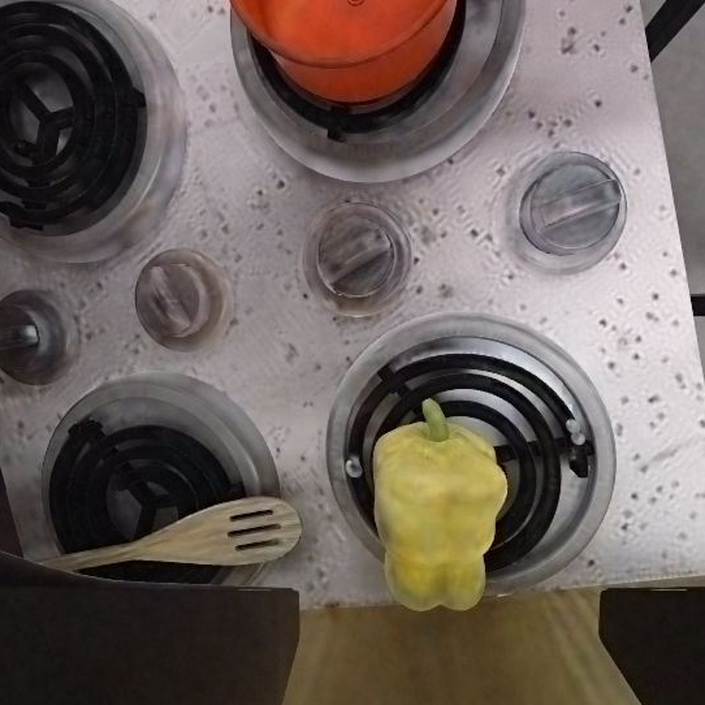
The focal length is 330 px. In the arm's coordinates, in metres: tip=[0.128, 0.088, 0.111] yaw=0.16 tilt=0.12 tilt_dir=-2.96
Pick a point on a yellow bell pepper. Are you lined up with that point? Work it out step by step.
Yellow bell pepper: at (445, 484)
Spot straight below the gripper: (444, 532)
Gap right in the image: about 0.000 m
Gap up in the image: about 0.017 m
Image right, in the arm's axes = (cos(yaw), sin(yaw)) = (cos(0.16), sin(0.16)) = (0.987, 0.159)
Image up, in the arm's axes = (-sin(yaw), cos(yaw)) = (-0.159, 0.987)
Move = gap right * image right + gap up * image up = 0.000 * (0.987, 0.159) + 0.017 * (-0.159, 0.987) = (-0.003, 0.017) m
Goal = tip + move = (0.128, 0.088) + (-0.003, 0.017) = (0.125, 0.105) m
Length of the move = sqrt((-0.003)^2 + 0.017^2) = 0.017 m
Lined up (within 0.02 m)? 0.017 < 0.02, so yes
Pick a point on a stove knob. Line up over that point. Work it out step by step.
Stove knob: at (342, 250)
Spot straight below the gripper: (444, 532)
Gap right in the image: about -0.043 m
Gap up in the image: about 0.094 m
Image right, in the arm's axes = (cos(yaw), sin(yaw)) = (cos(0.16), sin(0.16)) = (0.987, 0.159)
Image up, in the arm's axes = (-sin(yaw), cos(yaw)) = (-0.159, 0.987)
Move = gap right * image right + gap up * image up = -0.043 * (0.987, 0.159) + 0.094 * (-0.159, 0.987) = (-0.057, 0.086) m
Goal = tip + move = (0.128, 0.088) + (-0.057, 0.086) = (0.071, 0.174) m
Length of the move = sqrt((-0.057)^2 + 0.086^2) = 0.103 m
Lined up already (within 0.02 m)? 0.103 >= 0.02, so no
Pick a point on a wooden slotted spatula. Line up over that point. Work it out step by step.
Wooden slotted spatula: at (176, 544)
Spot straight below the gripper: (444, 532)
Gap right in the image: about -0.127 m
Gap up in the image: about -0.044 m
Image right, in the arm's axes = (cos(yaw), sin(yaw)) = (cos(0.16), sin(0.16)) = (0.987, 0.159)
Image up, in the arm's axes = (-sin(yaw), cos(yaw)) = (-0.159, 0.987)
Move = gap right * image right + gap up * image up = -0.127 * (0.987, 0.159) + (-0.044) * (-0.159, 0.987) = (-0.118, -0.064) m
Goal = tip + move = (0.128, 0.088) + (-0.118, -0.064) = (0.010, 0.024) m
Length of the move = sqrt((-0.118)^2 + (-0.064)^2) = 0.134 m
Lined up already (within 0.02 m)? 0.134 >= 0.02, so no
